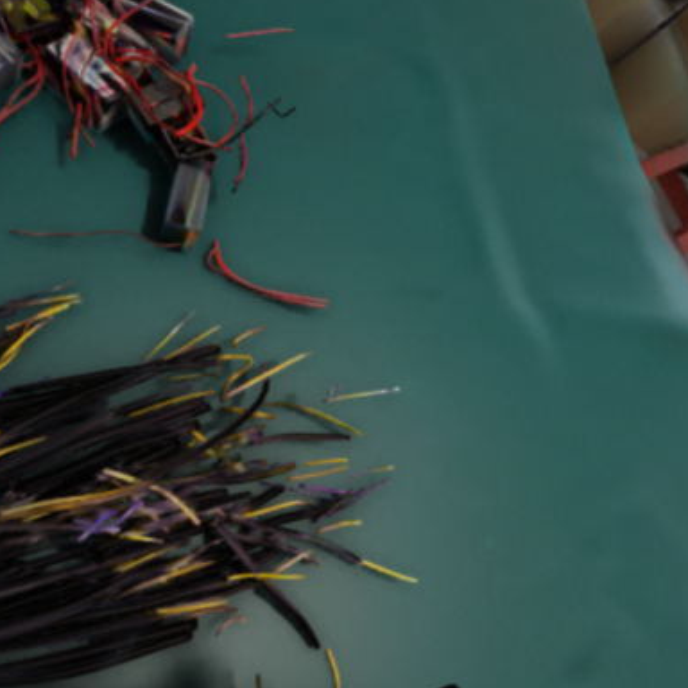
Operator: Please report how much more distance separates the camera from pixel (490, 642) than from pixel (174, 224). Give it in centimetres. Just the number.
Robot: 5.3
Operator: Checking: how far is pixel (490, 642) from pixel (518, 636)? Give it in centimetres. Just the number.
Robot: 2.4
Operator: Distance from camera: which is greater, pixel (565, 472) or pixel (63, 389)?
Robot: pixel (565, 472)
